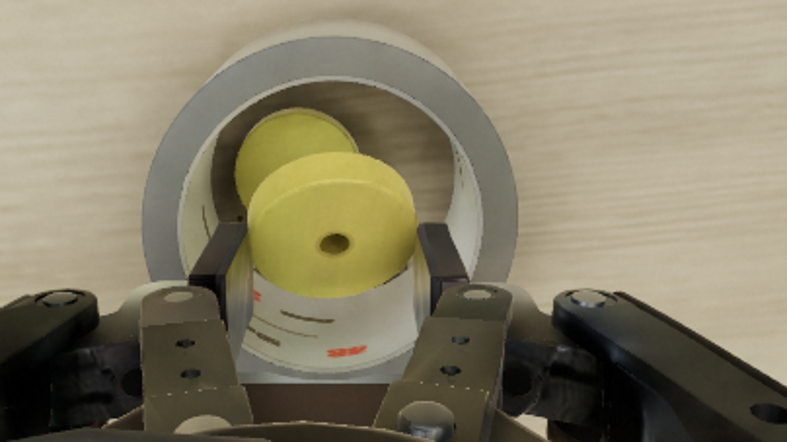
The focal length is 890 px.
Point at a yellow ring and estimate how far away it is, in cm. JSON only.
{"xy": [318, 203], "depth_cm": 18.2}
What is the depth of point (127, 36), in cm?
25.3
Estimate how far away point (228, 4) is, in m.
0.251
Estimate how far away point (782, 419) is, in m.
0.116
